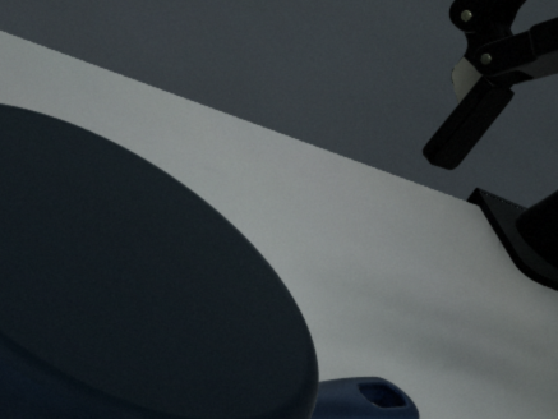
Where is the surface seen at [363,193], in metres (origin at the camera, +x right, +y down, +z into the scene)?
(0.040, -0.008, 1.194)

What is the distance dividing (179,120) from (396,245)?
11.8cm

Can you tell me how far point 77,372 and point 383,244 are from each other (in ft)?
1.514

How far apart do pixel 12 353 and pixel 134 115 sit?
16.50 inches

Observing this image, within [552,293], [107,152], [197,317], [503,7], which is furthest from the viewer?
[552,293]

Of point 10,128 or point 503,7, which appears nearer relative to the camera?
point 10,128

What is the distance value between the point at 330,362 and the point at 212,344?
0.268 m

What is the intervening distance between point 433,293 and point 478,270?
0.196ft

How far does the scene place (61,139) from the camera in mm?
815

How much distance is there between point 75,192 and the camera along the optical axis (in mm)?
792

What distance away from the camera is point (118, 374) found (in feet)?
2.362

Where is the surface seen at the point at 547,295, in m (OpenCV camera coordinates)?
(0.131, 0.042, 1.224)

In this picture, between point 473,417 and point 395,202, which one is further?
point 395,202

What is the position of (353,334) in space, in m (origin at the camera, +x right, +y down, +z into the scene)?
(0.031, 0.053, 1.060)

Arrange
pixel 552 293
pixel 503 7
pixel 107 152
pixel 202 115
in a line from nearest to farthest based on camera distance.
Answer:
pixel 107 152 → pixel 503 7 → pixel 202 115 → pixel 552 293

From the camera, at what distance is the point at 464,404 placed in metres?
1.068

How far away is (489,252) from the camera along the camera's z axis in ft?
4.025

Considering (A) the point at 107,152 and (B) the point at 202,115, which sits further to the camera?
(B) the point at 202,115

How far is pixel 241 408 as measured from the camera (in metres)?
0.742

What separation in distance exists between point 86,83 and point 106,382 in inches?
16.22

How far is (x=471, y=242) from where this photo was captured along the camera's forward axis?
1224 millimetres

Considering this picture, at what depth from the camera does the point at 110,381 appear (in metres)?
0.715

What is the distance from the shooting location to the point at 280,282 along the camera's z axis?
2.681 feet
